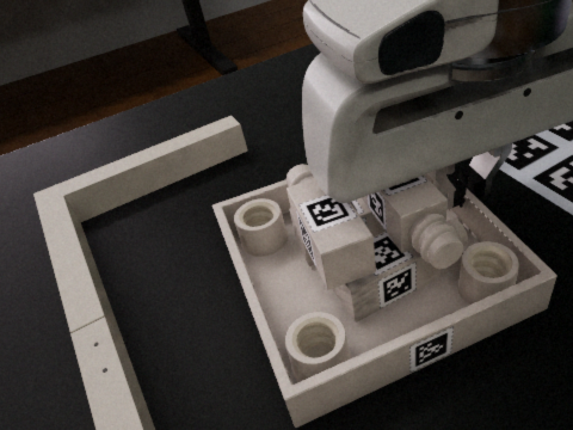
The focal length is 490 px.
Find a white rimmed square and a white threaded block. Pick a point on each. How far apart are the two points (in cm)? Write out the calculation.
White rimmed square: at (420, 333), depth ≈ 25.6 cm
White threaded block: at (399, 215), depth ≈ 27.3 cm
Offset in the image plane ≈ 6.2 cm
Depth offset = 27.3 - 25.6 = 1.7 cm
Distance = √(offset in the image plane² + depth offset²) = √(6.2² + 1.7²) = 6.4 cm
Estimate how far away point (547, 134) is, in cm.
42.4
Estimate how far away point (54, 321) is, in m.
0.327
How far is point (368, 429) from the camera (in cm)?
25.4
